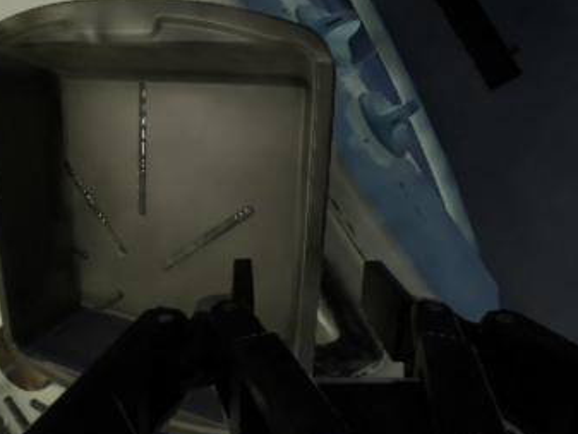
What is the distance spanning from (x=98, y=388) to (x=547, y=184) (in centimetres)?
117.2

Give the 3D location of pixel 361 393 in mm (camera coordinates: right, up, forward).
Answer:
(15, -39, 95)

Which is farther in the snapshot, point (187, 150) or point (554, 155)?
point (554, 155)

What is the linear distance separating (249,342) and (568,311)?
1255 mm

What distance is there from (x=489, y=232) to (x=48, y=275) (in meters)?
1.075

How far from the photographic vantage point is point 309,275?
7.48 inches

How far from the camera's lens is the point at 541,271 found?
1.110m

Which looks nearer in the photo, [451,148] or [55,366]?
[55,366]

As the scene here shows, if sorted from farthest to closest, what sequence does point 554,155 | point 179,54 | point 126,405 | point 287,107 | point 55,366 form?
point 554,155 > point 55,366 > point 287,107 > point 179,54 > point 126,405

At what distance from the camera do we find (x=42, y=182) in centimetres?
26.6

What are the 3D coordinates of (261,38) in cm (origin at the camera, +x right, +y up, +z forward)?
(-1.3, 7.5, 16.7)

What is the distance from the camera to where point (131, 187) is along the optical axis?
265 millimetres

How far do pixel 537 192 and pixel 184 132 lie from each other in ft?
3.449

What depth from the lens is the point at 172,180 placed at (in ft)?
0.834

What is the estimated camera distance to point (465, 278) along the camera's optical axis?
0.302m

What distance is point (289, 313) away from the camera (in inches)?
10.12

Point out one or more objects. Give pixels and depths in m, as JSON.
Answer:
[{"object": "grey baking pan", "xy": [76, 72], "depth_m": 0.247}]

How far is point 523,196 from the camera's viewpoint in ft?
3.516
